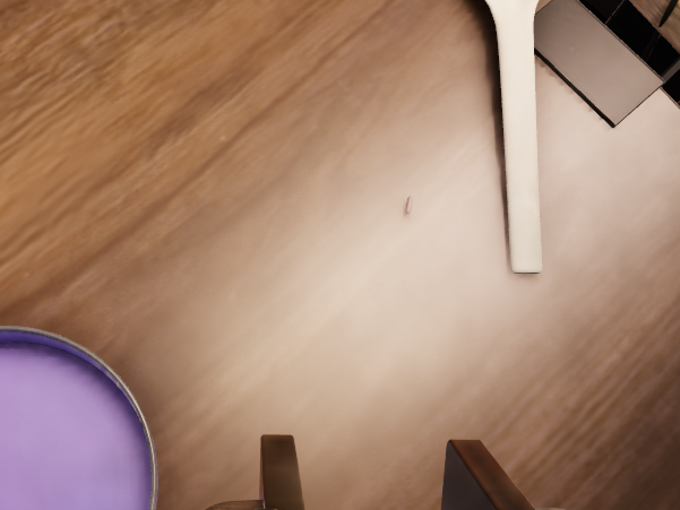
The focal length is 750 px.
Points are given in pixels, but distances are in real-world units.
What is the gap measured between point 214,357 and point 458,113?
0.122 m

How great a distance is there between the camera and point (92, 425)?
0.222m

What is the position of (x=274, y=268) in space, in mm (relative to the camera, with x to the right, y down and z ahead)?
(-22, 5, 249)

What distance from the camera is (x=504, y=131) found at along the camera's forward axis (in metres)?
0.269

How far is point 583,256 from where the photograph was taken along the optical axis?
26.5 cm

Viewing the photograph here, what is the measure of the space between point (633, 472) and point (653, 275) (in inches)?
2.60

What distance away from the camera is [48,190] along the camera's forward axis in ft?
0.808

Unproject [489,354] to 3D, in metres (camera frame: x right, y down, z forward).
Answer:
(0.048, 0.033, 0.249)

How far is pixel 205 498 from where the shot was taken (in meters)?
0.222

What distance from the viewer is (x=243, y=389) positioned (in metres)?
0.235

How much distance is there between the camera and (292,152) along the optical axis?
0.263 m

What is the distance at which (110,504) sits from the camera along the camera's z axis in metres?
0.215

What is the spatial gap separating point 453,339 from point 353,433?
0.148 feet

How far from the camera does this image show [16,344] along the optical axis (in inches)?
8.90

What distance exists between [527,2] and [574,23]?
0.069ft

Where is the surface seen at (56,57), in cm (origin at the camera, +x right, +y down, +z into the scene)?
(-10.1, -7.0, 26.2)

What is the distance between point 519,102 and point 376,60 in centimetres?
5.2
